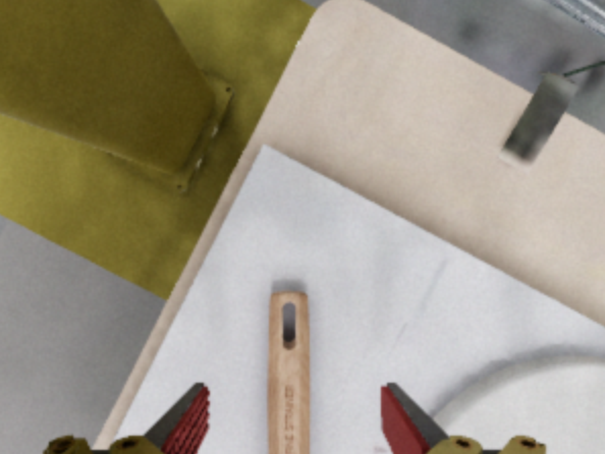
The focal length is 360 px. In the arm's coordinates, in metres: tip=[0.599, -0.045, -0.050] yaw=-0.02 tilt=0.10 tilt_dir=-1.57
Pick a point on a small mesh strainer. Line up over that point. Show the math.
Small mesh strainer: at (280, 369)
Spot straight below the gripper: (295, 391)
Offset right in the image ≈ -0.008 m
Offset up in the image ≈ 0.012 m
Image right, in the arm's axes = (cos(yaw), sin(yaw)) = (cos(-0.02), sin(-0.02)) = (1.000, -0.020)
Image up, in the arm's axes = (-sin(yaw), cos(yaw)) = (0.020, 1.000)
Move = offset right × image right + offset up × image up = -0.008 × (1.000, -0.020) + 0.012 × (0.020, 1.000) = (-0.008, 0.012) m
New position = tip + move = (0.599, -0.045) + (-0.008, 0.012) = (0.591, -0.033) m
Length of the move = √((-0.008)² + 0.012²) = 0.014 m
Lined up to begin with (within 0.02 m)? 0.014 < 0.02, so yes
